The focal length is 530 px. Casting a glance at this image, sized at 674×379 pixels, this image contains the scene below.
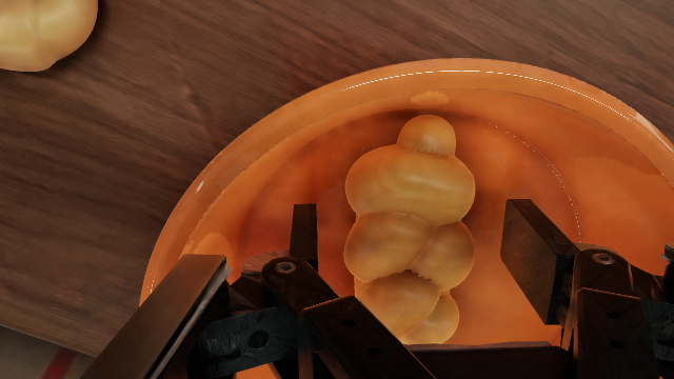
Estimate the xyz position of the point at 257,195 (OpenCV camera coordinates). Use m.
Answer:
(-0.025, 0.002, 0.170)

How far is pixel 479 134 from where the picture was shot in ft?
0.547

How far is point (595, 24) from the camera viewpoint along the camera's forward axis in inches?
6.22

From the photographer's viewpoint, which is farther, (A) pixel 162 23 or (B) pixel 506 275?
(B) pixel 506 275

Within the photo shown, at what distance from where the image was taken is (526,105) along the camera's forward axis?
0.143m

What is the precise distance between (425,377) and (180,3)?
0.121m

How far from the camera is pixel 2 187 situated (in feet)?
0.549

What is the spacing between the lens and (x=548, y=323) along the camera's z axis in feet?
0.454

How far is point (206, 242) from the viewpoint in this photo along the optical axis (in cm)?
15.5

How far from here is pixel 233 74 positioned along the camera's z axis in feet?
0.518

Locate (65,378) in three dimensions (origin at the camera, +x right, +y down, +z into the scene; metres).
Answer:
(-0.102, 0.071, 0.201)

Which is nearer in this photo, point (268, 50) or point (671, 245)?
point (671, 245)

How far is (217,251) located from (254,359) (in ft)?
0.176

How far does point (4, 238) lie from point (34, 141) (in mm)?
36

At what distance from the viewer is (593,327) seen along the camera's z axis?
0.093 metres

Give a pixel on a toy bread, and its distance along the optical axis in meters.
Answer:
[391, 207], 0.148 meters

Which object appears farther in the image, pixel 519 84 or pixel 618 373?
pixel 519 84

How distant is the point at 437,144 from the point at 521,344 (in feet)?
0.215
